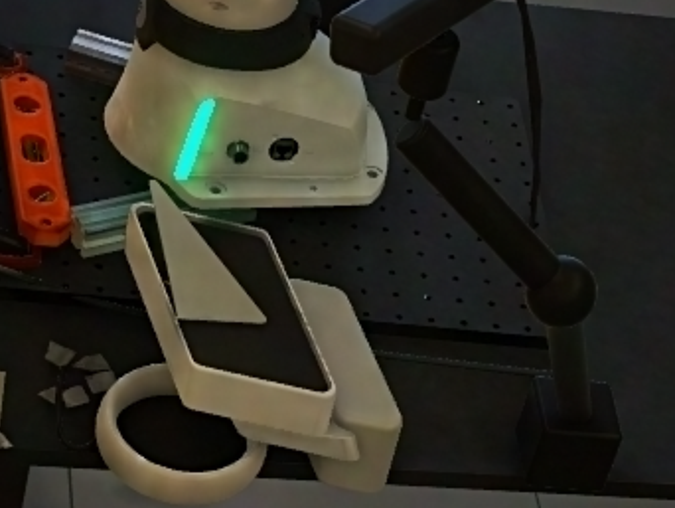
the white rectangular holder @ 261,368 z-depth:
6.1 feet
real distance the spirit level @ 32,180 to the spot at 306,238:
0.7 feet
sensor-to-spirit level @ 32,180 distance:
6.7 feet
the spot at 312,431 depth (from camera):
6.1 feet
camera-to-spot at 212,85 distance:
6.6 feet
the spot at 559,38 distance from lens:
7.9 feet
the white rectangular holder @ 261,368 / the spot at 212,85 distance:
0.9 feet
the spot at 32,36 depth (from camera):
7.4 feet
